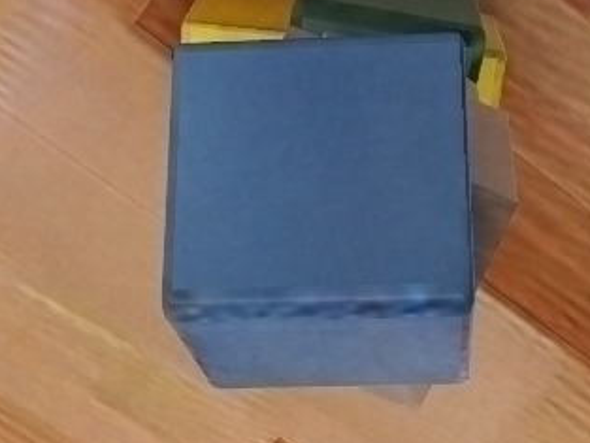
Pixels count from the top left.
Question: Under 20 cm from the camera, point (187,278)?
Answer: Yes

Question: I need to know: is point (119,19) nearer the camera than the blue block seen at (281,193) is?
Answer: No

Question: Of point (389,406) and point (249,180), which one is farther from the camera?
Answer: Point (389,406)

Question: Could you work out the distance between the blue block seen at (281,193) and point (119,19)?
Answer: About 14.6 cm

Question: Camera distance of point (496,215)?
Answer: About 13.1 cm

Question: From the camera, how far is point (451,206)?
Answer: About 11.6 cm

